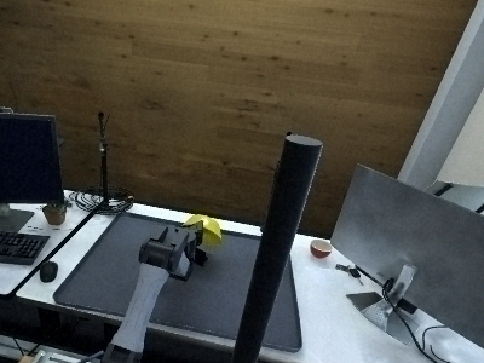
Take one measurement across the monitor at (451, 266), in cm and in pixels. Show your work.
Physical span ≈ 35.5 cm
Opposite edges: (431, 316), (474, 211)
Apparent span = √((474 - 431)² + (316 - 211)²) = 113 px
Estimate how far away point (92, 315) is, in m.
1.027
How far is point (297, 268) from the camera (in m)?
1.343
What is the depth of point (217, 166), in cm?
298.9
